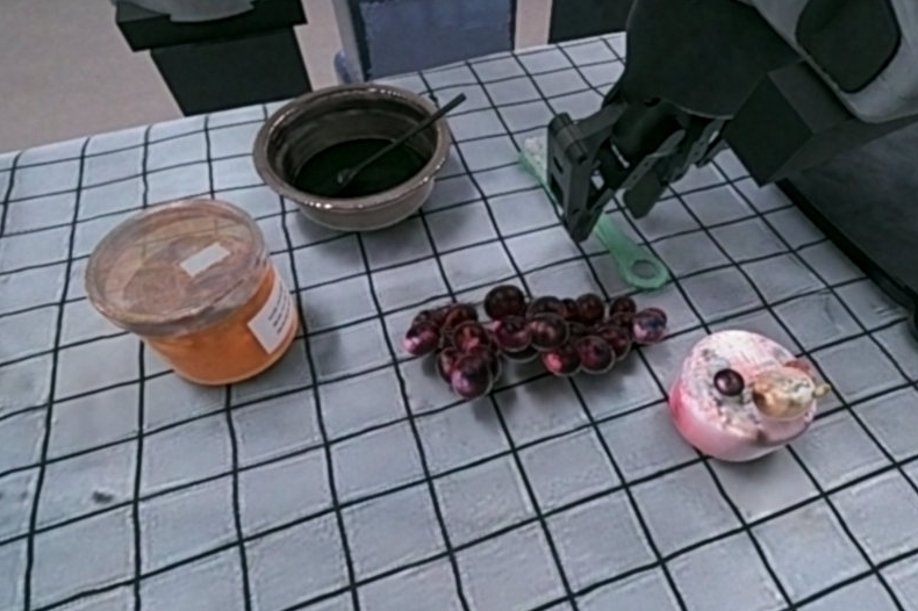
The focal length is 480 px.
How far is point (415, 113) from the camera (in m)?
0.356
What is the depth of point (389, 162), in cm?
36.9
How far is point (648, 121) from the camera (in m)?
0.225
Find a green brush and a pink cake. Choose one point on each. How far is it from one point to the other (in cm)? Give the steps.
Green brush: pixel (623, 253), depth ≈ 32.9 cm
Pink cake: pixel (738, 414), depth ≈ 23.2 cm
Gap in the image plane ≈ 10.5 cm
Depth gap = 32.9 - 23.2 = 9.7 cm
Straight-line distance = √(gap in the image plane² + depth gap²) = √(10.5² + 9.7²) = 14.3 cm
